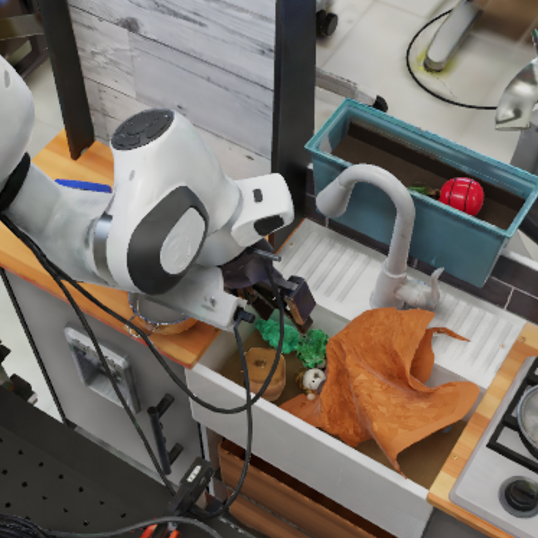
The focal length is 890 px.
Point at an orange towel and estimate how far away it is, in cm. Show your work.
Pixel: (391, 374)
Opposite edges: (329, 339), (445, 426)
Size in pixels = √((445 − 329)² + (426 − 339)²) = 145 px
Actual size ≈ 17.3 cm
Depth = focal length × actual size ÷ size in pixels = 890 × 17.3 ÷ 145 = 106.2 cm
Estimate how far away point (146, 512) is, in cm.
86.2
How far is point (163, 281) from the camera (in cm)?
86.4
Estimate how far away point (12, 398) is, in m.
0.934
